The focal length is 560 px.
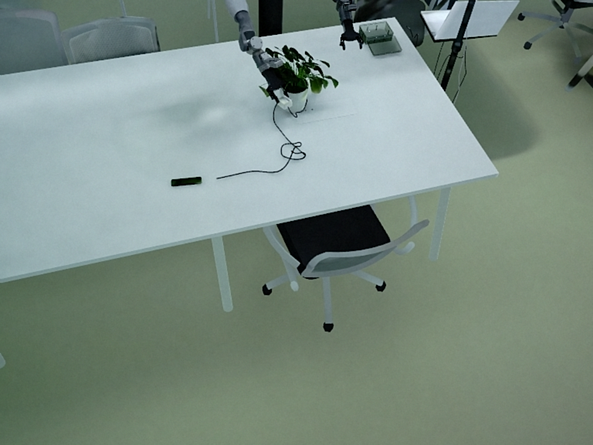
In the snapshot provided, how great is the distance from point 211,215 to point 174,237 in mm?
176

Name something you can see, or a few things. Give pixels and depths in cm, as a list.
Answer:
- white panel (486,18): 273.4 cm
- green potted plant (296,86): 253.5 cm
- open box (380,39): 292.7 cm
- chair (121,41): 280.1 cm

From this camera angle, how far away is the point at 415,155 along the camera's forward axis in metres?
2.49

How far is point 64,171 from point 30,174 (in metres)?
0.14

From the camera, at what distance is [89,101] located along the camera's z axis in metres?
2.60

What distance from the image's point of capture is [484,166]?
2.47 metres

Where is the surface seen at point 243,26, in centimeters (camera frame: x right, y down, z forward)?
(-23.1, -85.5, 242.6)

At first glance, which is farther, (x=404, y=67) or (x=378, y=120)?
(x=404, y=67)

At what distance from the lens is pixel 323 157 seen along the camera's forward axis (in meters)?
2.46

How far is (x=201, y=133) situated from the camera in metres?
2.51

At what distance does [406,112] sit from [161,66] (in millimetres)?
1230

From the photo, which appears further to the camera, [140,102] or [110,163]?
[140,102]

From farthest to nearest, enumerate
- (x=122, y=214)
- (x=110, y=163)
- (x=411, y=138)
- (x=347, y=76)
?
1. (x=347, y=76)
2. (x=411, y=138)
3. (x=110, y=163)
4. (x=122, y=214)

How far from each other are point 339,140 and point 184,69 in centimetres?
87.8

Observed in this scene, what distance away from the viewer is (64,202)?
225.4cm

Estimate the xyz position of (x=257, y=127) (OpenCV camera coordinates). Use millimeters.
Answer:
(-179, -438, 2551)

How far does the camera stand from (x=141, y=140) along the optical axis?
246.9 centimetres

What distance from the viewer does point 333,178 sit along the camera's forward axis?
2.39 metres
